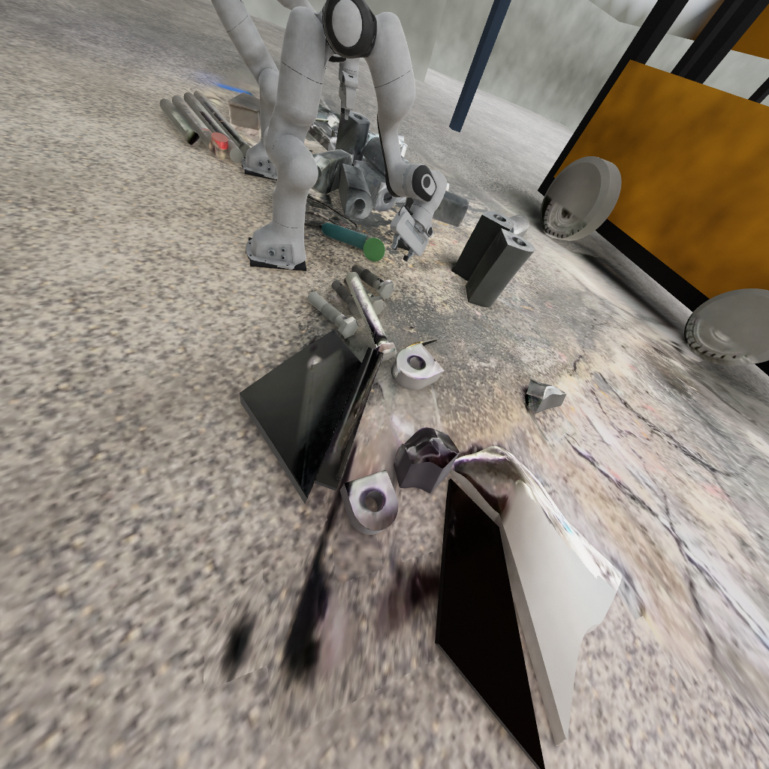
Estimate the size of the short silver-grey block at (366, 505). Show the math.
Physical span: about 12.3 cm
Opposite edges: (347, 512), (396, 496)
Apparent span = sqrt((396 - 347)^2 + (512 - 496)^2) = 52 px
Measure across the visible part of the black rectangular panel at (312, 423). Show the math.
Physical span: about 29.1 cm
Opposite edges: (271, 450), (373, 385)
Apparent span = sqrt((373 - 271)^2 + (450 - 385)^2) = 121 px
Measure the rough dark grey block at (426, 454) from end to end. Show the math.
Physical span: about 17.9 cm
Opposite edges: (409, 488), (439, 431)
Apparent span = sqrt((439 - 409)^2 + (488 - 431)^2) = 64 px
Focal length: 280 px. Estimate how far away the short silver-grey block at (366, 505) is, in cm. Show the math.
Depth = focal length * physical span / apparent span = 280 * 12.3 / 52 = 66.2 cm
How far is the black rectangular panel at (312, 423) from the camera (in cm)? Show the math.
Depth = focal length * physical span / apparent span = 280 * 29.1 / 121 = 67.3 cm
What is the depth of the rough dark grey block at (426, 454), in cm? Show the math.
Depth = focal length * physical span / apparent span = 280 * 17.9 / 64 = 78.3 cm
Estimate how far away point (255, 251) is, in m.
1.053
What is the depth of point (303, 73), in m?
0.722
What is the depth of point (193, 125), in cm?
150.0
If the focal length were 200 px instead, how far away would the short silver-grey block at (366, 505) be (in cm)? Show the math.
Depth = focal length * physical span / apparent span = 200 * 12.3 / 52 = 47.3 cm
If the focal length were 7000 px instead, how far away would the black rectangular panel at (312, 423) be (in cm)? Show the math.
Depth = focal length * physical span / apparent span = 7000 * 29.1 / 121 = 1683.5 cm
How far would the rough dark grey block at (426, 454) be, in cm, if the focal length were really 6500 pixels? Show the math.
Depth = focal length * physical span / apparent span = 6500 * 17.9 / 64 = 1818.0 cm
